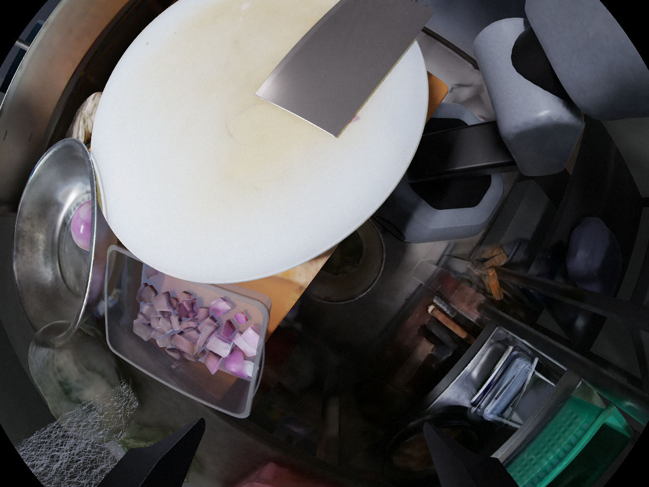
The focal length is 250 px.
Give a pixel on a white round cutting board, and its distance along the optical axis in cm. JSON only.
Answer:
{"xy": [195, 203], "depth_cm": 21.7}

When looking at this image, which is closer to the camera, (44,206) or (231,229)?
(231,229)

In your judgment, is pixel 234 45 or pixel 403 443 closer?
pixel 234 45

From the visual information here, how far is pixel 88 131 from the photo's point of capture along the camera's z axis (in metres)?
0.30

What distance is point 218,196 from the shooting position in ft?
0.71

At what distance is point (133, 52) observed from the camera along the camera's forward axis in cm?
21.2

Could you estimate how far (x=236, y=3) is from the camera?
203 mm

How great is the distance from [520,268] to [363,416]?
0.78 meters

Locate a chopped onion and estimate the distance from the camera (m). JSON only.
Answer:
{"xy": [233, 361], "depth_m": 0.313}

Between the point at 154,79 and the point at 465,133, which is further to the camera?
the point at 465,133

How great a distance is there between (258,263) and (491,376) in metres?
0.54

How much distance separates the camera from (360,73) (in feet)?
0.65

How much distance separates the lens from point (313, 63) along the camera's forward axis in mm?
201

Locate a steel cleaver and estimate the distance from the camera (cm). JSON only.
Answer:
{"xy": [370, 39], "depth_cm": 19.6}

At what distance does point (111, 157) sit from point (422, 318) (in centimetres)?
88.6

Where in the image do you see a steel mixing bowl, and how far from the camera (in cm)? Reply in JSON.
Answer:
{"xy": [70, 273], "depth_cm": 30.2}

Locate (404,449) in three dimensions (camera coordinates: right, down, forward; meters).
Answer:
(0.217, 0.556, 0.503)

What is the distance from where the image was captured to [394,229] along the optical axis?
0.85 meters

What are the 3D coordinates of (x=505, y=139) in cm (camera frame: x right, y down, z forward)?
(26.0, -15.0, 28.0)

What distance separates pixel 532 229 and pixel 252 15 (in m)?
1.02

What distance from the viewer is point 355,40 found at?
0.645ft
